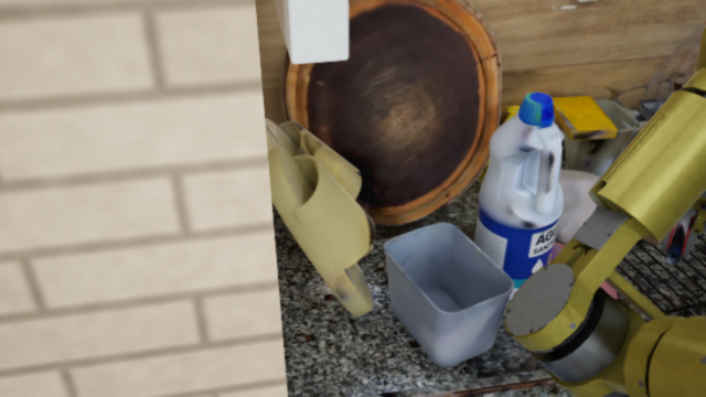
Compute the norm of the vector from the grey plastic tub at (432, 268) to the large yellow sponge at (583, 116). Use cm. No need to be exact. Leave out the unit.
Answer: 38
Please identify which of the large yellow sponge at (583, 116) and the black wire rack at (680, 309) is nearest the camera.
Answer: black wire rack
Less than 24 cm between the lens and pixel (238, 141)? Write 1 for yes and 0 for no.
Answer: 0
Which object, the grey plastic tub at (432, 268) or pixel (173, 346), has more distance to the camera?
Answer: grey plastic tub at (432, 268)
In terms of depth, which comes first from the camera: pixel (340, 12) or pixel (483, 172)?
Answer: pixel (340, 12)
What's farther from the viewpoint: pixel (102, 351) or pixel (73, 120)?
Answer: pixel (102, 351)
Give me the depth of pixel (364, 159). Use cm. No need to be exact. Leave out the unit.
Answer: 106
